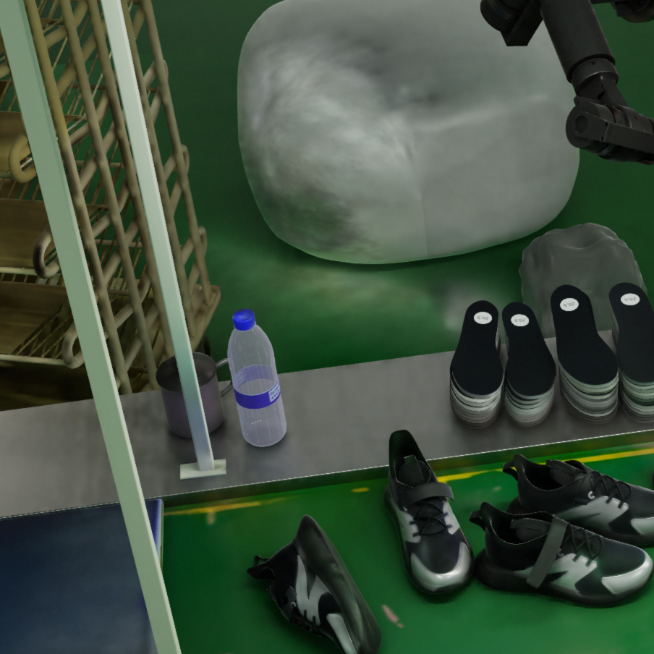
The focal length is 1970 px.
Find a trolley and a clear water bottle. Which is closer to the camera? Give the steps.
Trolley: at (133, 317), depth ≈ 409.3 cm
Clear water bottle: at (249, 351), depth ≈ 281.1 cm
Depths: 281.1 < 409.3
Answer: clear water bottle
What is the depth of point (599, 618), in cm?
262.8
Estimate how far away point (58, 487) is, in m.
2.887
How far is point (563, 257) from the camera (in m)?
4.155
